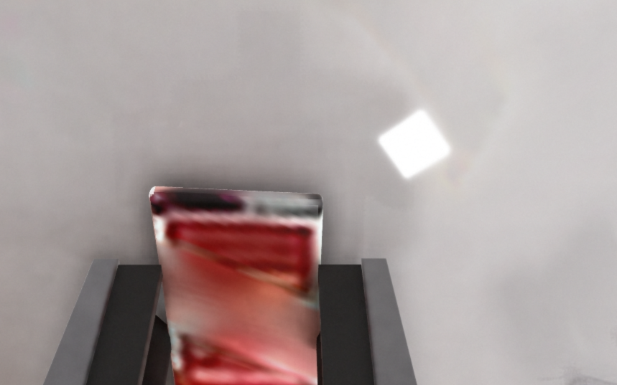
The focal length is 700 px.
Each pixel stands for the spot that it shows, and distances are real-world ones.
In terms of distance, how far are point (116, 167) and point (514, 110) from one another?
0.253ft

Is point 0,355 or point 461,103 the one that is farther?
point 0,355

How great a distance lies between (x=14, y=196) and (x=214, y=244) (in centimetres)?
4.6

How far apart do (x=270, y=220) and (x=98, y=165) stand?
0.128 ft

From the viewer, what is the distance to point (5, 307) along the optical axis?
0.491ft

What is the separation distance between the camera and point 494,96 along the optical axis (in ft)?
0.43

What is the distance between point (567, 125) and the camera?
0.13 meters

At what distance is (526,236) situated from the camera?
0.14 metres

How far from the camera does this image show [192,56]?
0.13 meters

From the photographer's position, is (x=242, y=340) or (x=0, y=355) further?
(x=0, y=355)

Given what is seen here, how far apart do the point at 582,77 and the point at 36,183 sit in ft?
0.35

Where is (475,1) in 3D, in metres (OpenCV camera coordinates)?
(0.029, -0.034, 0.124)

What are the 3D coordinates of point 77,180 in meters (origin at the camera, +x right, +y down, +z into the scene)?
(-0.046, -0.002, 0.137)

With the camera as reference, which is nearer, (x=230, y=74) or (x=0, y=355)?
(x=230, y=74)

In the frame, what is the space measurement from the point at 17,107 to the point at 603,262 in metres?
0.12

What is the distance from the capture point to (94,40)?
12.5cm

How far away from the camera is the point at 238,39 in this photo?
12.6 centimetres

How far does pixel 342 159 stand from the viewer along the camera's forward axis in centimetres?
13.6

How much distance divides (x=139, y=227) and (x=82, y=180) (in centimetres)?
1.5

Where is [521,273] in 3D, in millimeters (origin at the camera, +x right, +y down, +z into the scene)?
(45, 17, 149)

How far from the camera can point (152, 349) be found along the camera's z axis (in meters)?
0.12
